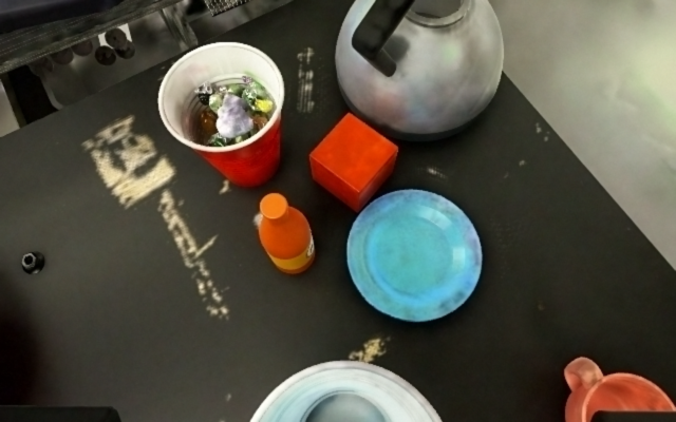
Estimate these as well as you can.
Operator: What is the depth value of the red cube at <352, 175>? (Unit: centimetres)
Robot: 32.4 centimetres
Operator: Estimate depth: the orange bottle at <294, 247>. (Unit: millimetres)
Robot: 285 millimetres
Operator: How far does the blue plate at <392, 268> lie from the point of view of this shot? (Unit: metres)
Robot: 0.339 metres
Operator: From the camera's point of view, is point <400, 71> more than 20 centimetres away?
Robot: Yes
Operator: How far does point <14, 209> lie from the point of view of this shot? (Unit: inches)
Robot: 14.4 inches
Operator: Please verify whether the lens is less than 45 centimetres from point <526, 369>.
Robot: Yes
